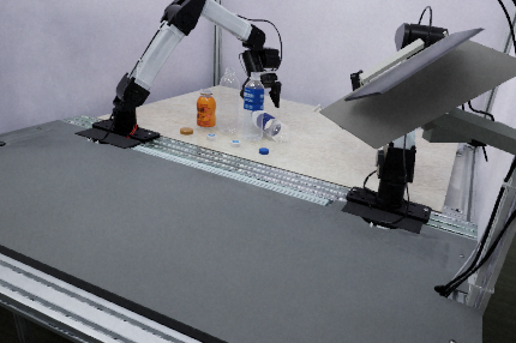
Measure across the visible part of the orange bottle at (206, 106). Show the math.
Physical size ≈ 12.5 cm
Edges: (206, 88), (206, 128)
Size in the image = 128 - 88 = 40 px
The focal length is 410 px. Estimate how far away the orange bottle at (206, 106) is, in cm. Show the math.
Distance from the camera = focal length × physical size / size in the image = 410 × 12.5 / 40 = 128.1 cm
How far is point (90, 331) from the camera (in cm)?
54.2
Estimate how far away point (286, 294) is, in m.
0.653
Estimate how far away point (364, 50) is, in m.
1.641
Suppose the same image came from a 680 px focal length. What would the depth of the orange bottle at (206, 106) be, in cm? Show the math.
Distance from the camera = focal length × physical size / size in the image = 680 × 12.5 / 40 = 212.5 cm
